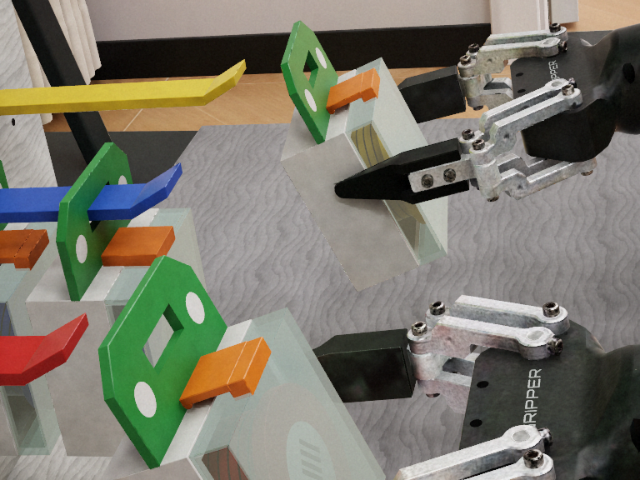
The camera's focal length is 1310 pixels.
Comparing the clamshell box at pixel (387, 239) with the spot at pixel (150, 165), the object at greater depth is the spot at pixel (150, 165).
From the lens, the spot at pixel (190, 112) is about 1.80 metres away.
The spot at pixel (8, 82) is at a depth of 0.67 metres.
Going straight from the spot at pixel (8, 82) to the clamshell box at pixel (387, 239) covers 0.22 metres.
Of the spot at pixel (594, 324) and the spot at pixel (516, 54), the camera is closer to the spot at pixel (516, 54).
